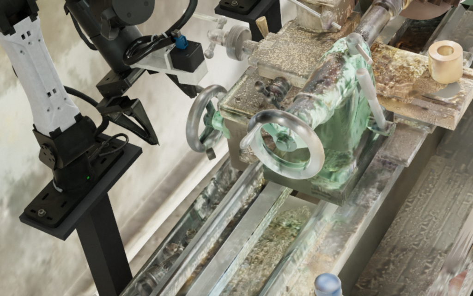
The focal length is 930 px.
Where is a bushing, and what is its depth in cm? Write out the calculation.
Position in the image: (440, 67)
Opposite edges: (445, 40), (445, 83)
Size in the image = 83 - 40 = 43 px
Real size ≈ 6.9 cm
Distance = focal length * real size / size in the image = 930 * 6.9 / 43 = 149.2 cm
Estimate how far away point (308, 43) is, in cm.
148.8
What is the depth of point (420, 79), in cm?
145.8
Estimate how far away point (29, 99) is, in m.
1.44
